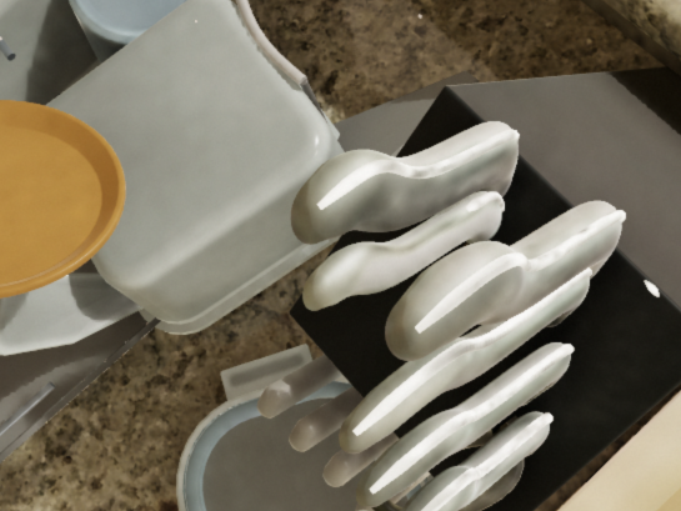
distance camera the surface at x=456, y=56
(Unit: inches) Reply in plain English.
It's roughly 22.5 in from the lens.
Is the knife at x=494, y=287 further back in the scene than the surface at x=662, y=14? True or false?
false
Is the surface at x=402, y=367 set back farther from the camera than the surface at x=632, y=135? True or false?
false
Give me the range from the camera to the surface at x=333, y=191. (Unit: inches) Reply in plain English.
Its depth is about 9.2 in.
